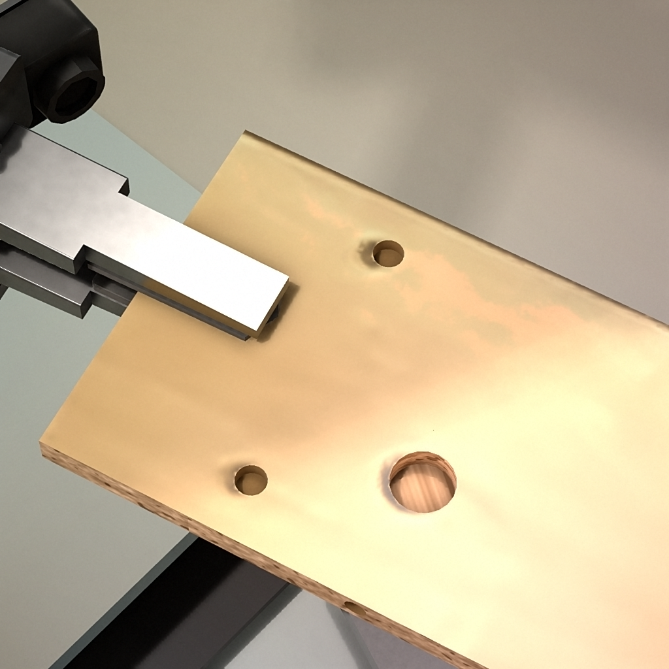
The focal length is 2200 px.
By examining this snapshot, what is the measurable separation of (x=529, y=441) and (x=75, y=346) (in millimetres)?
1091

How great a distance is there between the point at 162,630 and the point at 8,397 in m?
0.204

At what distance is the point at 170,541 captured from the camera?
147.2cm

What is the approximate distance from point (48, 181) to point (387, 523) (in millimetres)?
109

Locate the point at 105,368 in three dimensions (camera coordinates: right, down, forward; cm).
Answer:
(-5.0, 0.8, 48.3)

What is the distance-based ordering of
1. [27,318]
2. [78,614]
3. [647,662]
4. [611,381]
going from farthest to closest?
1. [27,318]
2. [78,614]
3. [611,381]
4. [647,662]

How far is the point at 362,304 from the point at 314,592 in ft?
0.221

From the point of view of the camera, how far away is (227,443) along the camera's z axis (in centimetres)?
47.5

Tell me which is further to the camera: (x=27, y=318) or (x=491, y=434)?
(x=27, y=318)

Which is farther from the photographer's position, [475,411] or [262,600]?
[262,600]

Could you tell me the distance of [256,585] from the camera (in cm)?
159.5

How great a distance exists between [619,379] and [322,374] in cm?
6.5

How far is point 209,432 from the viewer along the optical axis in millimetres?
476

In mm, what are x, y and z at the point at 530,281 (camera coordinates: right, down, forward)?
(44, -12, 495)

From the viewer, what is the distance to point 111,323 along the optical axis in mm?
1553

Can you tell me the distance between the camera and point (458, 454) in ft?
1.557

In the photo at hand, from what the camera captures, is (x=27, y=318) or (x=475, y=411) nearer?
(x=475, y=411)

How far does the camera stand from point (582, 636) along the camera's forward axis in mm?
456

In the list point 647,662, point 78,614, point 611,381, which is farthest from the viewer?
point 78,614

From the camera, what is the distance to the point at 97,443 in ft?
1.555

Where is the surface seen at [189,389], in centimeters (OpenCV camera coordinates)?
(-3.2, 1.2, 48.1)

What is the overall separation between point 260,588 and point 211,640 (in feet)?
0.172

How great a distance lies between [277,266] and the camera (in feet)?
1.627
